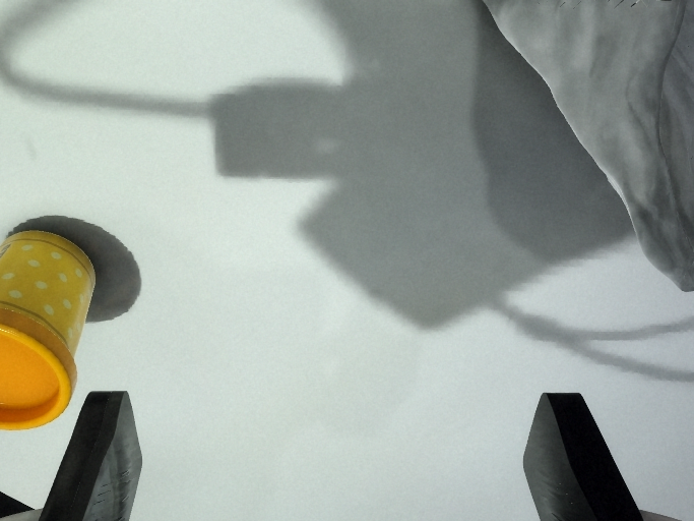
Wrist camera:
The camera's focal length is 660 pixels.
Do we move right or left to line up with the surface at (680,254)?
right
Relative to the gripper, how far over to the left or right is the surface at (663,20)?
6 centimetres to the right
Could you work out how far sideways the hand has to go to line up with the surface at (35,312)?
9 centimetres to the left
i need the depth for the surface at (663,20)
12 centimetres
